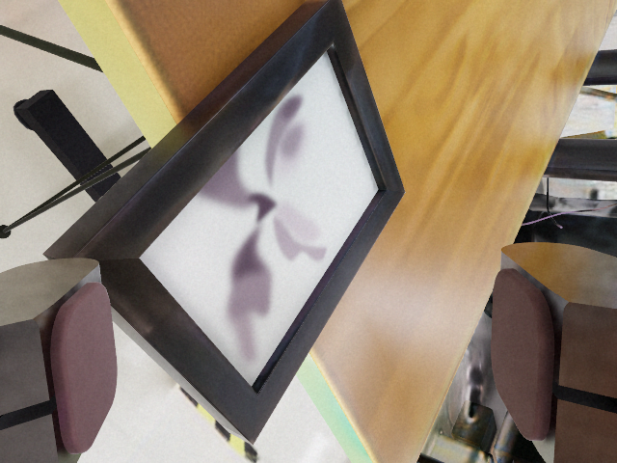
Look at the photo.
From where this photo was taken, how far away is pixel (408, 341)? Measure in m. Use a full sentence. The distance from the camera to pixel (408, 341) is 0.350m.
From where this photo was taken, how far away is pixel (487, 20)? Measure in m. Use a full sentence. The distance from the camera to pixel (487, 20) is 0.388m.
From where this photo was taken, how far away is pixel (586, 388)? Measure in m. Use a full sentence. The distance from the camera to pixel (586, 388) is 0.084m.
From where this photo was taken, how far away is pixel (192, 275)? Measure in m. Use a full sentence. The distance from the camera to pixel (192, 275) is 0.177m.
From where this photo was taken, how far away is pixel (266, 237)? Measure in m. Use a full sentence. The distance from the camera to pixel (266, 237) is 0.205m.
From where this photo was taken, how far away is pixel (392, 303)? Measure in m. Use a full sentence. The distance from the camera to pixel (392, 303) is 0.324m.
